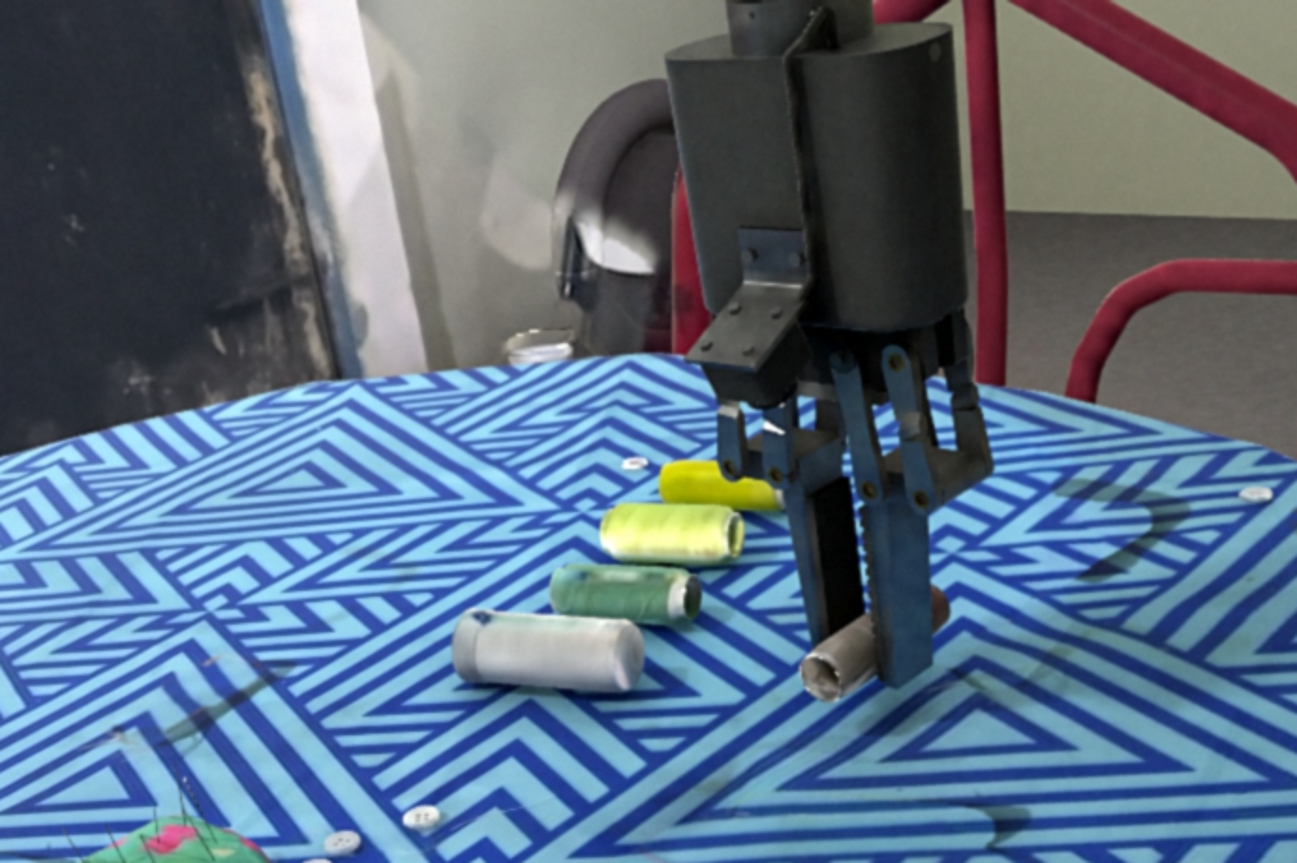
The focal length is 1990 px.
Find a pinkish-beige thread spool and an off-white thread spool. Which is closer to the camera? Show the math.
Pinkish-beige thread spool: pixel (845, 653), depth ≈ 64.3 cm
Off-white thread spool: pixel (528, 653), depth ≈ 71.2 cm
Compare the depths: 64.3 < 71.2
Answer: pinkish-beige thread spool
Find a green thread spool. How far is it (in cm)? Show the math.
Location: (627, 593)
Edges: (550, 590), (701, 597)
Apparent size = √((701 − 550)² + (597 − 590)²) = 151 px
Actual size ≈ 5.9 cm
Depth = focal length × actual size / apparent size = 1990 × 5.9 / 151 = 77.8 cm
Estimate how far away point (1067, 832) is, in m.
0.58
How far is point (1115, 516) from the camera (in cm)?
77.9
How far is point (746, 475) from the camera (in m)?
0.66
